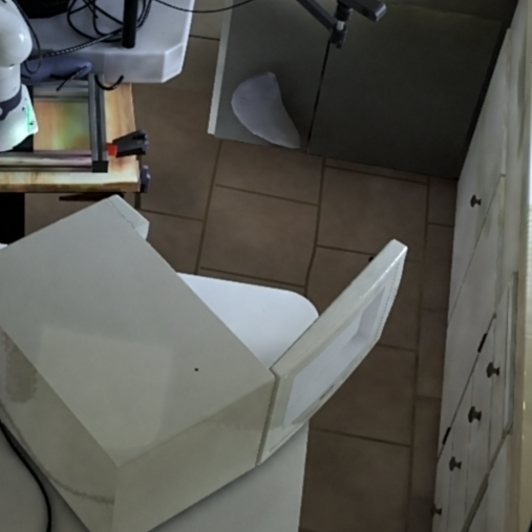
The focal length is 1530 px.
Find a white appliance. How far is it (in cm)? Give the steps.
Location: (87, 368)
Opposite edges: (84, 208), (245, 472)
Size in pixels = sqrt((245 - 84)^2 + (472 - 208)^2) = 309 px
Physical size: about 59.4 cm
Depth = focal length * physical size / size in pixels = 1530 * 59.4 / 309 = 294.1 cm
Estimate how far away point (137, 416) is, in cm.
267.0
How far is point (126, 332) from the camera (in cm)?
279.3
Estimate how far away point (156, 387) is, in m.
2.71
